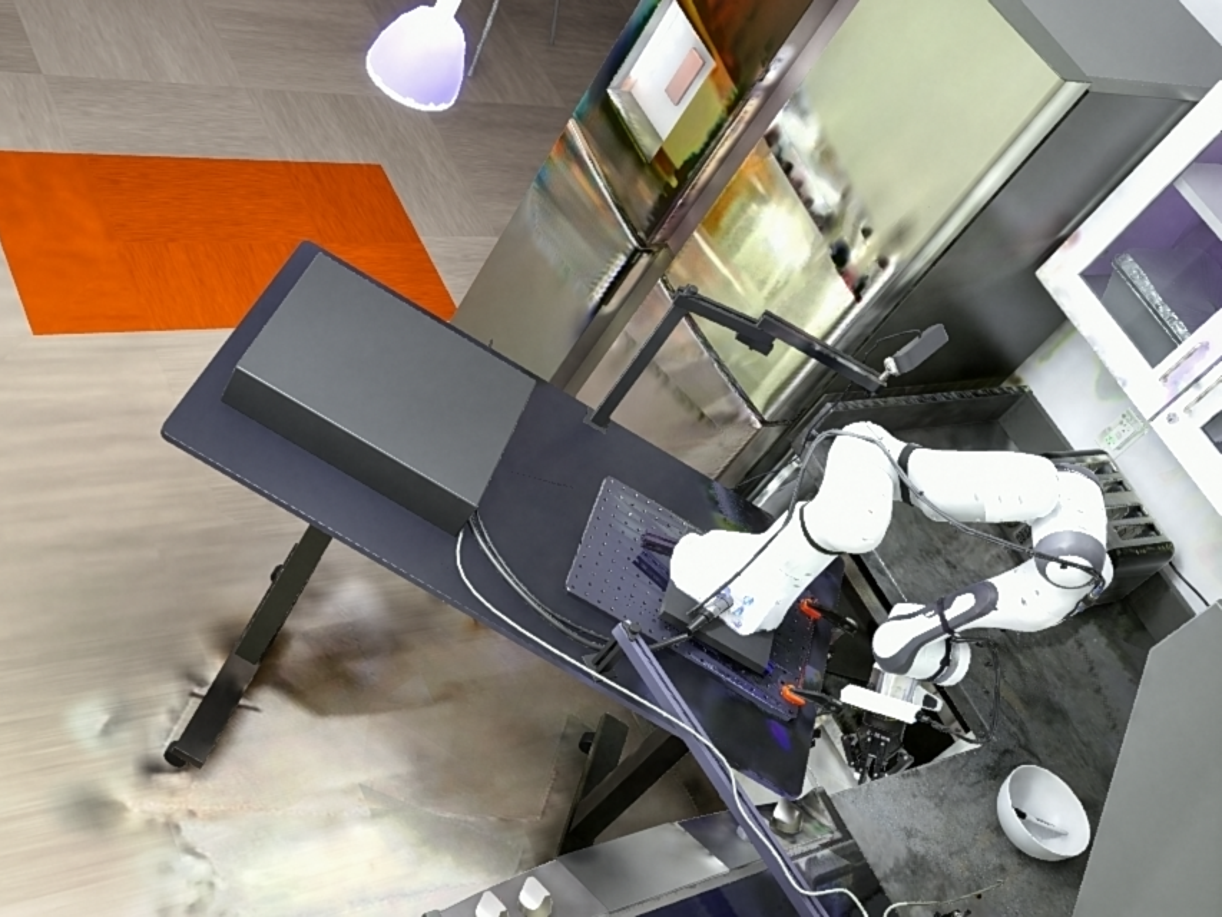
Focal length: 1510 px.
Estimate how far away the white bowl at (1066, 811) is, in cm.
251.2
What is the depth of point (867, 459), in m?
2.389
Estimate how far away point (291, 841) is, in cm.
300.2
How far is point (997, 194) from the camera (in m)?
2.650
